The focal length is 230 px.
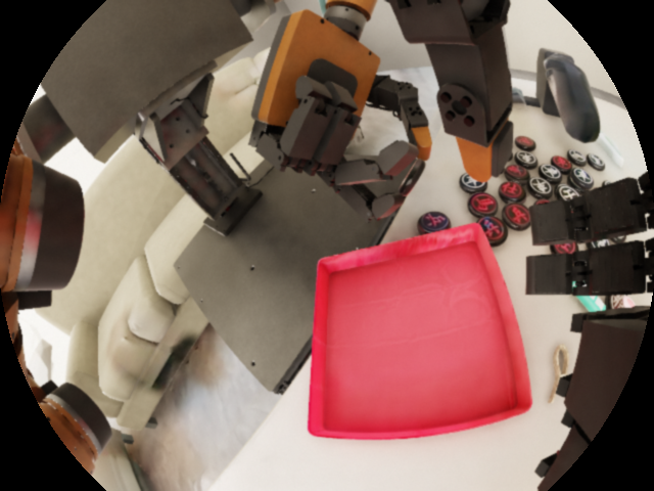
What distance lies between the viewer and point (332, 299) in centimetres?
26.9

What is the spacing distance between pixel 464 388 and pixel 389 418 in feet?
0.24

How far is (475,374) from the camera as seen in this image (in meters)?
0.15

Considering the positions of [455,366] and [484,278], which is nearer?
[455,366]

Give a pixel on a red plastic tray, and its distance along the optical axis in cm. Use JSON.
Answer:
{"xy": [440, 363], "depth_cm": 17.5}

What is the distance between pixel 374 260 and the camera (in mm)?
270

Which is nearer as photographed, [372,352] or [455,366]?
[455,366]

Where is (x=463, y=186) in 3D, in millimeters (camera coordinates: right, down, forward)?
(193, -83, 274)

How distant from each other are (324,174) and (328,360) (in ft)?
0.63

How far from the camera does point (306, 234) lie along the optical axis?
45.2 centimetres

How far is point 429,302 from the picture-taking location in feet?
0.71

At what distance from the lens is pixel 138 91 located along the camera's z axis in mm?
187

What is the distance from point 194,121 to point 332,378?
58.1 cm

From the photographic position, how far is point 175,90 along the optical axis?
0.23 m

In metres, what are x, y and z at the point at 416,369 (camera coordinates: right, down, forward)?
(0.085, 0.118, 0.182)

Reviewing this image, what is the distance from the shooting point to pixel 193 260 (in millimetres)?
598

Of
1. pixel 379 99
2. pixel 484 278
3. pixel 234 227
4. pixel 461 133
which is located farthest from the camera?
pixel 234 227

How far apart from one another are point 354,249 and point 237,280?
25.8 cm
